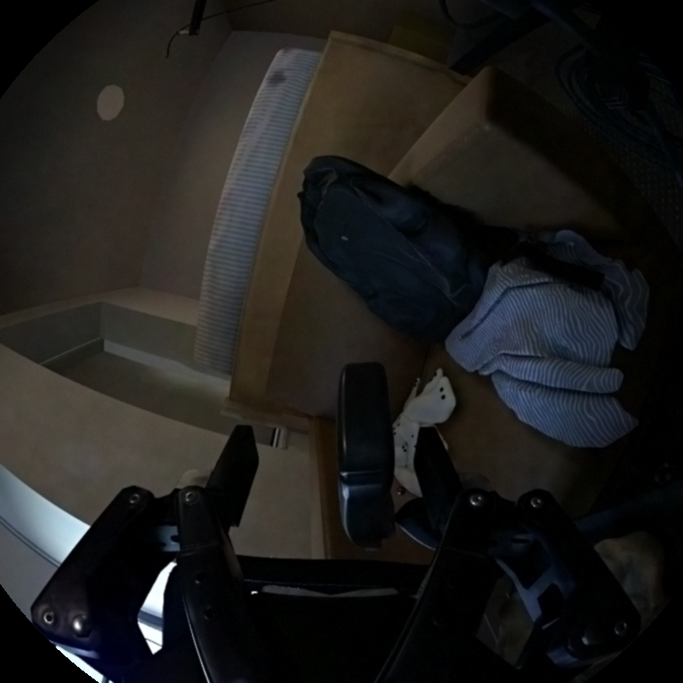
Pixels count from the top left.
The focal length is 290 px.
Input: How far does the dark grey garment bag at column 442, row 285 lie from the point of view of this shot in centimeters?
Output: Close to 52.7 centimetres.
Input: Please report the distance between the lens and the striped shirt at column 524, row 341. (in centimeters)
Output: Its depth is about 32.2 centimetres.
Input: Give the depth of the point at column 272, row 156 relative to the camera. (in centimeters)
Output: It's about 82.1 centimetres away.
